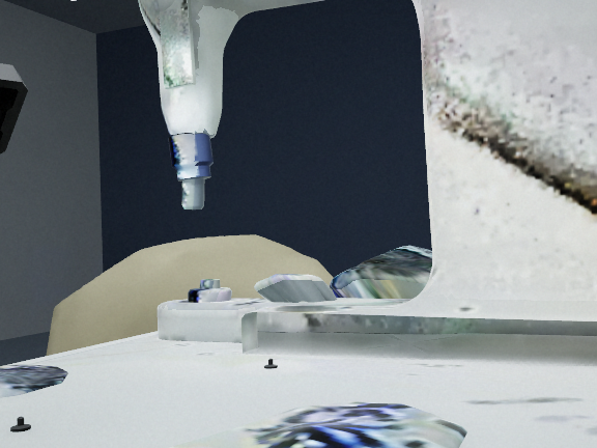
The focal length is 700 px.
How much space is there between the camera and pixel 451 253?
369 millimetres

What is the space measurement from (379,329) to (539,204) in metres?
0.144

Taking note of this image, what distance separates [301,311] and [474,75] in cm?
15.5

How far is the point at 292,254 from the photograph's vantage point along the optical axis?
1.391 meters

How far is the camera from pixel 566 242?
0.344m

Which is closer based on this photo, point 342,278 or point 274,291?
point 274,291

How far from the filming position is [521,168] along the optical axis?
35.2 centimetres

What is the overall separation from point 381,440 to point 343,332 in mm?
256

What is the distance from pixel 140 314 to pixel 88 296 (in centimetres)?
8.6

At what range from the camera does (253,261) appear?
1.301 metres

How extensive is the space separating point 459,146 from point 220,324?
7.21 inches

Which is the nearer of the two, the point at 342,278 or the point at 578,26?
the point at 578,26

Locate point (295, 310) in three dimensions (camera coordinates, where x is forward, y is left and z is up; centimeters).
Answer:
(38.7, 0.1, -4.8)

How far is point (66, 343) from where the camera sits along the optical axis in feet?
3.497

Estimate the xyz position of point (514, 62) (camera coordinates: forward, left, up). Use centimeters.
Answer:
(35.0, -10.9, 8.2)

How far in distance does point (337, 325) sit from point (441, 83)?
17.8 cm

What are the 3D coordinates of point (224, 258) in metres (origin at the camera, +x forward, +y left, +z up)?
(1.259, 0.133, -0.063)

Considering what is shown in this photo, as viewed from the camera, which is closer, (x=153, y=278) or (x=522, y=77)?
(x=522, y=77)

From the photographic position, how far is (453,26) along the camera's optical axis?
361mm

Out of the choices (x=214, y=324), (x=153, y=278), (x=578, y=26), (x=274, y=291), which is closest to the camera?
(x=578, y=26)

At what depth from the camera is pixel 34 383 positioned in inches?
12.71

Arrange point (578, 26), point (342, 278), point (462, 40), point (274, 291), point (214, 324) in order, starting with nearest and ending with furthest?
point (578, 26) → point (462, 40) → point (274, 291) → point (214, 324) → point (342, 278)

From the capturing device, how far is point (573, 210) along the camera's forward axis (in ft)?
1.121
